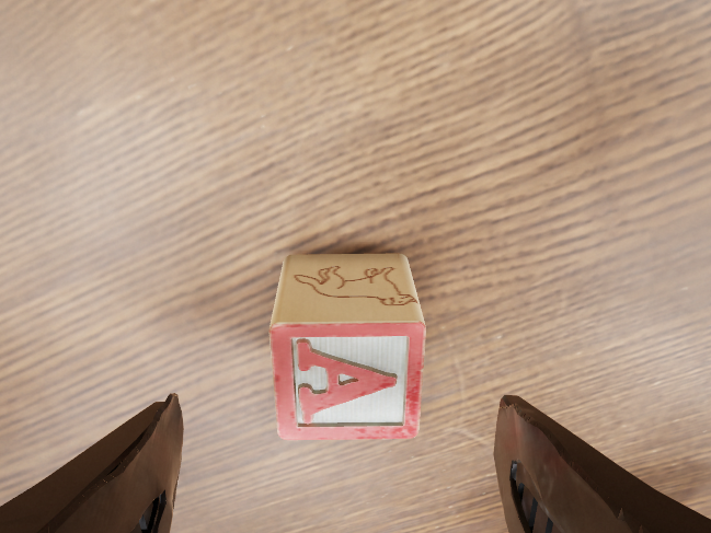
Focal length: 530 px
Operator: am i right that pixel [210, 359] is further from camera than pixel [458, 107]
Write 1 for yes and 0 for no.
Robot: 1
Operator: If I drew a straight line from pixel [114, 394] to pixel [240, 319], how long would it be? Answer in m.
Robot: 0.044
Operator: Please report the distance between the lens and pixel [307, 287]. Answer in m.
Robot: 0.110
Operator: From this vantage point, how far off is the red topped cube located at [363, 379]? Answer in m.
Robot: 0.105
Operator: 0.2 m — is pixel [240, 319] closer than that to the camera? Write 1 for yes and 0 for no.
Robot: 1
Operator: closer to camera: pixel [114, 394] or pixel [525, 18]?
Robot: pixel [525, 18]
